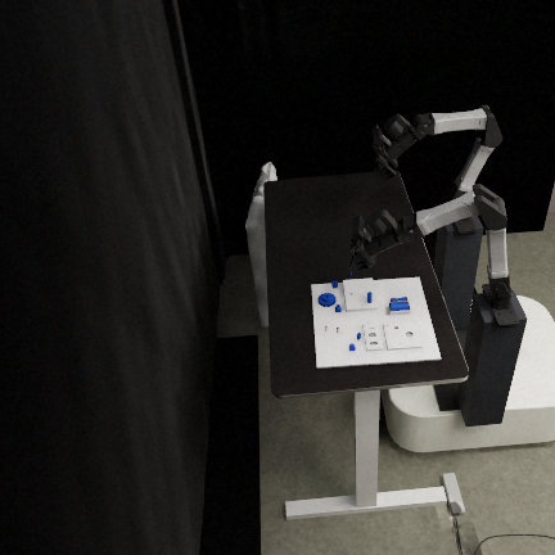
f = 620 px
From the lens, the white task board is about 6.4 feet away.
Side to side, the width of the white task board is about 1.3 feet.
